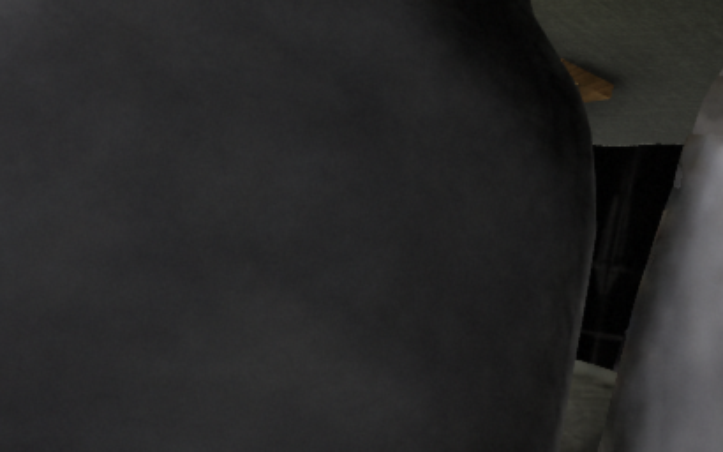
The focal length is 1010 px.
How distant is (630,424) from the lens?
62 millimetres

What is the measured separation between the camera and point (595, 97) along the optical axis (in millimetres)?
543

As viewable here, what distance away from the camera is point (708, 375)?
0.059 metres

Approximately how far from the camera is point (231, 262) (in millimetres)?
44

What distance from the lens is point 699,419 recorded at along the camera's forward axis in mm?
59

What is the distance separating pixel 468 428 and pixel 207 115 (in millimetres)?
18

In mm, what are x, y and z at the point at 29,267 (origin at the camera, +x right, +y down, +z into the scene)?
(-13, 1, 42)

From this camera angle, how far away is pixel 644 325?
0.063 m

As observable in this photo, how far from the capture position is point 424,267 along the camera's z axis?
4.6 cm

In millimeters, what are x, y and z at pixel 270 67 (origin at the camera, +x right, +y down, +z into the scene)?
(-4, -7, 47)

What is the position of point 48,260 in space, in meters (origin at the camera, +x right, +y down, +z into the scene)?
(-0.012, 0.001, 0.042)

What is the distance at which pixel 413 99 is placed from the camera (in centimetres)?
4.9

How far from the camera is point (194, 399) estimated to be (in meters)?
0.042
